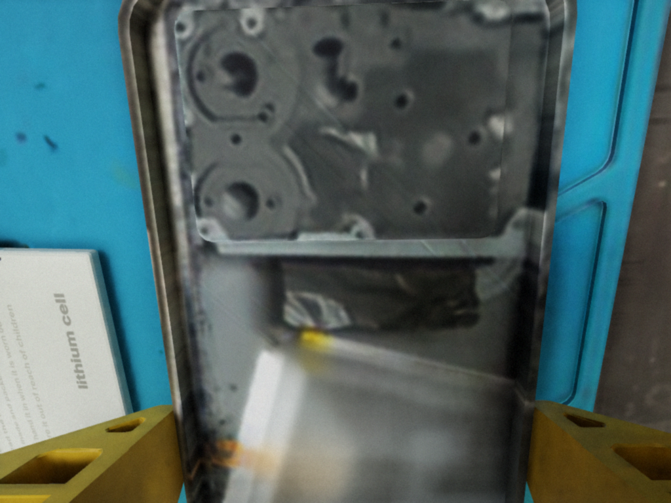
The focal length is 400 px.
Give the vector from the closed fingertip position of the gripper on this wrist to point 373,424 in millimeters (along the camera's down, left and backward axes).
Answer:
(0, -5, 2)

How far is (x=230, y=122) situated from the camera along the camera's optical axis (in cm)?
7.4

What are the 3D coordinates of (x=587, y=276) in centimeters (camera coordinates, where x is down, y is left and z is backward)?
(0.6, -6.7, -10.6)

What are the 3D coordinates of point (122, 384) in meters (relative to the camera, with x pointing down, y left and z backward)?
(0.038, 0.062, -0.116)

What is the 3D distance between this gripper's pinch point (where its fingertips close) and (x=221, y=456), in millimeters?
32

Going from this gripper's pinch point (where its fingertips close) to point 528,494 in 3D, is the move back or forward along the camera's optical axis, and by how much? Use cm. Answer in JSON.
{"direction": "forward", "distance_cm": 3.6}

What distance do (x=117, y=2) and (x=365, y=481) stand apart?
0.12 m

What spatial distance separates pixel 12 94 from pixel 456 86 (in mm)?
103

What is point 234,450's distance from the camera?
94 mm

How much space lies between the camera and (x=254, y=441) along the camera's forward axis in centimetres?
9.3

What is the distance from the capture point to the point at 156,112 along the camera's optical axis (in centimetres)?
7.6

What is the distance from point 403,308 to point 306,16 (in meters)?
0.06

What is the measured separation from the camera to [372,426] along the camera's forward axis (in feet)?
0.30

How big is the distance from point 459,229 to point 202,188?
50 millimetres

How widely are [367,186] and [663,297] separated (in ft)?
0.31

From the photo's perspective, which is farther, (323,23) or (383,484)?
(383,484)

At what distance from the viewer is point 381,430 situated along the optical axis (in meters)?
0.09

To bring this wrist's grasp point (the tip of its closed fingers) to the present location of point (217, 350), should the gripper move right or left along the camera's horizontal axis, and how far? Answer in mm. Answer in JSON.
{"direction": "left", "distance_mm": 30}

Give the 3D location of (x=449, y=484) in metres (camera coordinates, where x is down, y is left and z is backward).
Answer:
(0.055, -0.027, -0.094)

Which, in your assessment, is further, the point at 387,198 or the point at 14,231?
the point at 14,231

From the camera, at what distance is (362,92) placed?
72 millimetres

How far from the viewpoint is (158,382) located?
0.395 feet

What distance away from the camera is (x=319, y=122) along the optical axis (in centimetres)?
7.4

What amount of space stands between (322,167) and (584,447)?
0.07m
